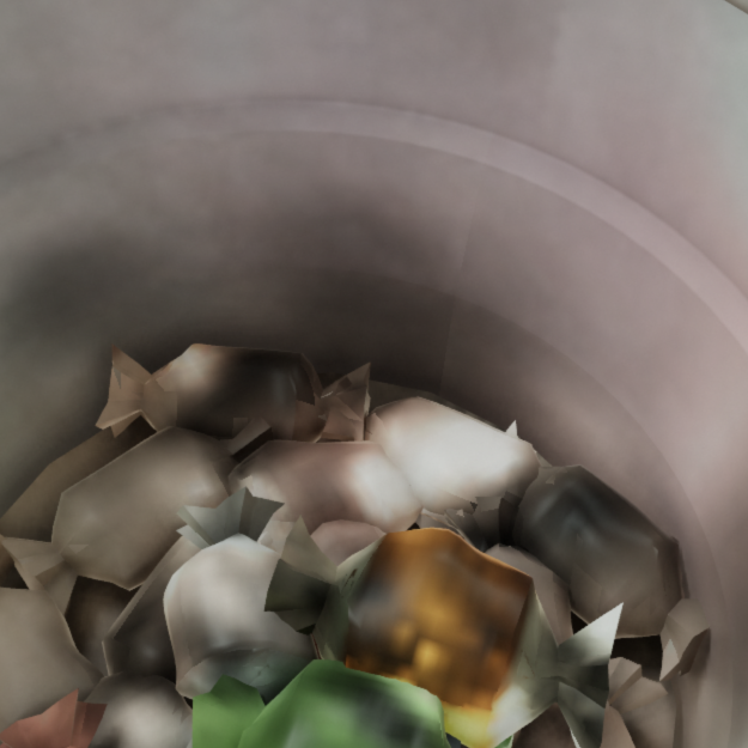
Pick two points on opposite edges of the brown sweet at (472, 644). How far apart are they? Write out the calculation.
True size ≈ 2.1 cm
Edge pixels: (277, 563), (606, 700)
Apparent size = √((606 − 277)² + (700 − 563)²) = 356 px
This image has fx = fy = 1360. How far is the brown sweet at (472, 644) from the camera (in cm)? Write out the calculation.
Depth = focal length × true size ÷ apparent size = 1360 × 2.1 ÷ 356 = 8.0 cm
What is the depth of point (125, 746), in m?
0.09
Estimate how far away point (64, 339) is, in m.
0.10
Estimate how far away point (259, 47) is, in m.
0.09
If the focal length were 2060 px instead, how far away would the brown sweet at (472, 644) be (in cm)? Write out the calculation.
Depth = focal length × true size ÷ apparent size = 2060 × 2.1 ÷ 356 = 12.2 cm
